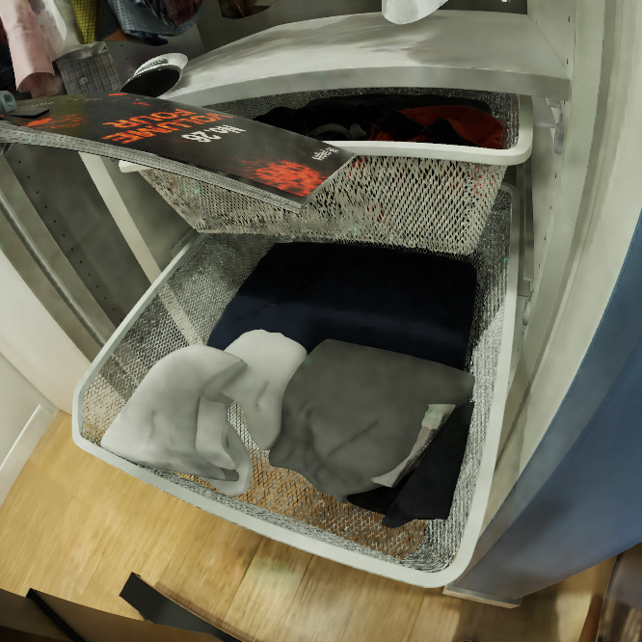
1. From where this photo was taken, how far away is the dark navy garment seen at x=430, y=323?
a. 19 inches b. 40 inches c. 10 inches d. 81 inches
a. 19 inches
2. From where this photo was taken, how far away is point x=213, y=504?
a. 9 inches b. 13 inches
b. 13 inches
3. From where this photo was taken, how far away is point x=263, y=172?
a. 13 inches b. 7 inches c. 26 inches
b. 7 inches
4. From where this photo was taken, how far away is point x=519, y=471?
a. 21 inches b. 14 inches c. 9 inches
b. 14 inches
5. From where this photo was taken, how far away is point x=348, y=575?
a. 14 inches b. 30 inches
b. 30 inches
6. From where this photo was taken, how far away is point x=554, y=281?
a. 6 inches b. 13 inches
b. 13 inches
